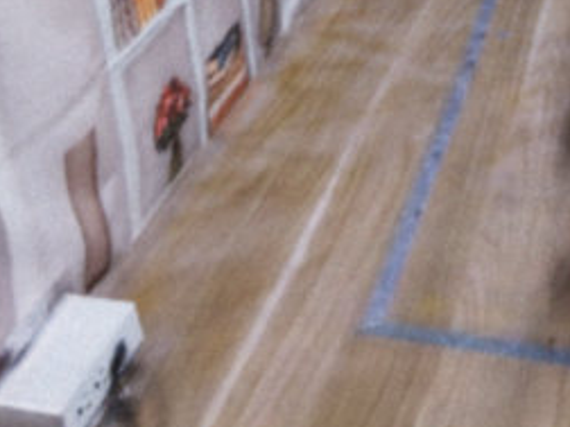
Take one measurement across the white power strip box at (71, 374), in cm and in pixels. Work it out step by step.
Physical size ≈ 8.4 cm
Edge pixels: (25, 344), (107, 397)
Size in the image = √((107 - 25)² + (397 - 344)²) = 98 px
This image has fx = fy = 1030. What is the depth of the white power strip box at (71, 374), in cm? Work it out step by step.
Distance from the camera = focal length · physical size / size in the image = 1030 · 8.4 / 98 = 88.3 cm
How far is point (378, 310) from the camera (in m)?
0.957
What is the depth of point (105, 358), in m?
0.872
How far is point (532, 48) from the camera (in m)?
1.358
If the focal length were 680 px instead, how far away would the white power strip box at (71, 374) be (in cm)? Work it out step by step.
Distance from the camera = focal length · physical size / size in the image = 680 · 8.4 / 98 = 58.3 cm
